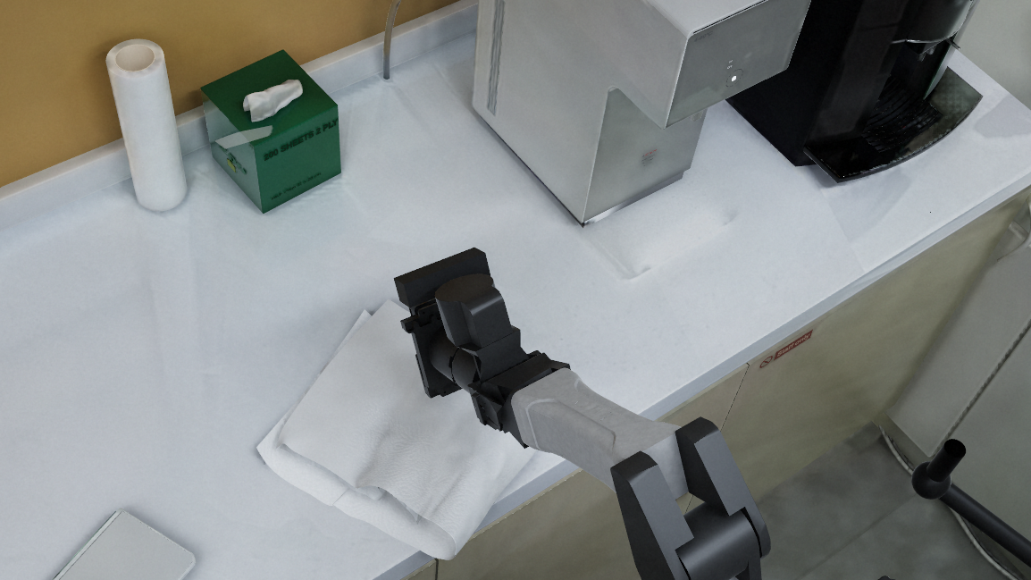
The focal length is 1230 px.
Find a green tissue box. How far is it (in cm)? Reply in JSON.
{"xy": [291, 155], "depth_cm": 144.5}
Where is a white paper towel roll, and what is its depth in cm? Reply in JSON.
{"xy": [145, 155], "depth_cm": 139.2}
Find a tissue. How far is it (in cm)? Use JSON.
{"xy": [284, 92], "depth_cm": 141.7}
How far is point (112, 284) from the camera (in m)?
1.406
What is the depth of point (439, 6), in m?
1.647
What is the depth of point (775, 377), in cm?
167.6
